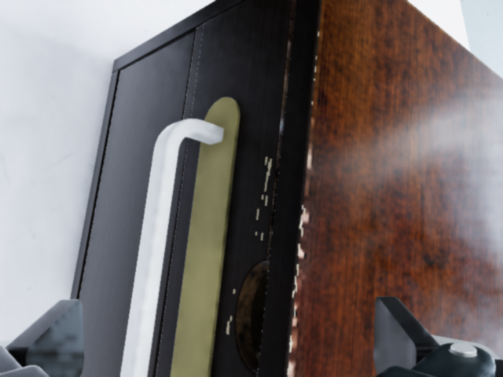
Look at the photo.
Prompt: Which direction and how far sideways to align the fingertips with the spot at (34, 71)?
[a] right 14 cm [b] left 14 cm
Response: b

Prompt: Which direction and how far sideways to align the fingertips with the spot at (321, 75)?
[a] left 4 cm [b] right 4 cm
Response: b

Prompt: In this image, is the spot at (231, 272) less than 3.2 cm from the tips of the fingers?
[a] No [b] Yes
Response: a

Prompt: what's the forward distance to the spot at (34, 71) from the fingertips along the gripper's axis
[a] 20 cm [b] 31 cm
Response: a

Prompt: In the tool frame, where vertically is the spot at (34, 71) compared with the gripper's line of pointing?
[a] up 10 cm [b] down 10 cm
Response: a

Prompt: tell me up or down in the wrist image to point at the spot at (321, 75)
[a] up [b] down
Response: a

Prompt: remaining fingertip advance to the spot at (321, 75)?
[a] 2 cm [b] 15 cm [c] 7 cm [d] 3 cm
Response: c

